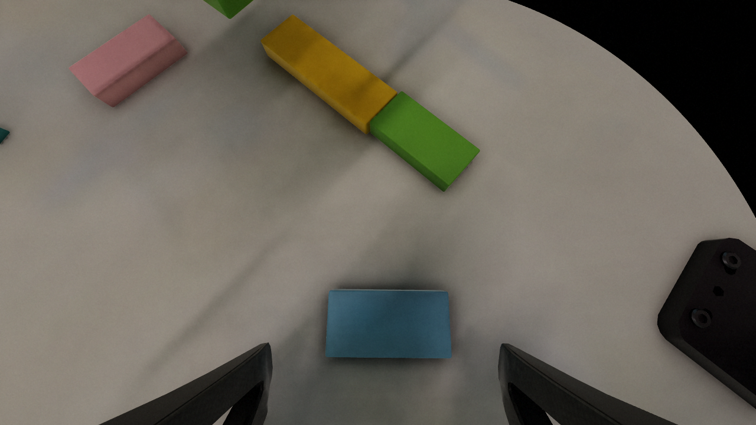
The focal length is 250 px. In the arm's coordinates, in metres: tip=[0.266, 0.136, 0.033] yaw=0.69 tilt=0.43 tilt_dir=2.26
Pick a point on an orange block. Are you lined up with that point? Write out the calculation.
Orange block: pixel (344, 78)
Going straight down, the gripper lands at: (381, 337)
Error right in the picture ≈ -0.024 m
Error up in the picture ≈ 0.153 m
Picture right, in the arm's axes = (cos(yaw), sin(yaw)) = (cos(0.69), sin(0.69)) = (0.771, 0.637)
Picture up, in the arm's axes = (-sin(yaw), cos(yaw)) = (-0.637, 0.771)
Move = error right * picture right + error up * picture up = -0.024 * (0.771, 0.637) + 0.153 * (-0.637, 0.771) = (-0.116, 0.103) m
New position = tip + move = (0.266, 0.136) + (-0.116, 0.103) = (0.150, 0.239) m
Distance to move = sqrt((-0.116)^2 + 0.103^2) = 0.155 m
Lined up (within 0.02 m)? 0.155 >= 0.02, so no
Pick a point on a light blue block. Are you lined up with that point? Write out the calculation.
Light blue block: pixel (415, 313)
Going straight down, the gripper lands at: (381, 337)
Error right in the picture ≈ 0.017 m
Error up in the picture ≈ 0.011 m
Picture right, in the arm's axes = (cos(yaw), sin(yaw)) = (cos(0.69), sin(0.69)) = (0.771, 0.637)
Picture up, in the arm's axes = (-sin(yaw), cos(yaw)) = (-0.637, 0.771)
Move = error right * picture right + error up * picture up = 0.017 * (0.771, 0.637) + 0.011 * (-0.637, 0.771) = (0.006, 0.019) m
New position = tip + move = (0.266, 0.136) + (0.006, 0.019) = (0.272, 0.155) m
Distance to move = sqrt(0.006^2 + 0.019^2) = 0.01992 m
Lined up (within 0.02 m)? 0.01992 < 0.02, so yes
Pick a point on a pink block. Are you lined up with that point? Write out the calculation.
Pink block: pixel (136, 60)
Going straight down, the gripper lands at: (381, 337)
Error right in the picture ≈ -0.161 m
Error up in the picture ≈ 0.166 m
Picture right, in the arm's axes = (cos(yaw), sin(yaw)) = (cos(0.69), sin(0.69)) = (0.771, 0.637)
Picture up, in the arm's axes = (-sin(yaw), cos(yaw)) = (-0.637, 0.771)
Move = error right * picture right + error up * picture up = -0.161 * (0.771, 0.637) + 0.166 * (-0.637, 0.771) = (-0.230, 0.025) m
New position = tip + move = (0.266, 0.136) + (-0.230, 0.025) = (0.036, 0.161) m
Distance to move = sqrt((-0.230)^2 + 0.025^2) = 0.231 m
Lined up (within 0.02 m)? 0.231 >= 0.02, so no
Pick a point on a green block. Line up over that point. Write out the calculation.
Green block: pixel (421, 150)
Going straight down, the gripper lands at: (381, 337)
Error right in the picture ≈ 0.024 m
Error up in the picture ≈ 0.102 m
Picture right, in the arm's axes = (cos(yaw), sin(yaw)) = (cos(0.69), sin(0.69)) = (0.771, 0.637)
Picture up, in the arm's axes = (-sin(yaw), cos(yaw)) = (-0.637, 0.771)
Move = error right * picture right + error up * picture up = 0.024 * (0.771, 0.637) + 0.102 * (-0.637, 0.771) = (-0.046, 0.094) m
New position = tip + move = (0.266, 0.136) + (-0.046, 0.094) = (0.220, 0.230) m
Distance to move = sqrt((-0.046)^2 + 0.094^2) = 0.105 m
Lined up before the move (within 0.02 m)? 0.105 >= 0.02, so no
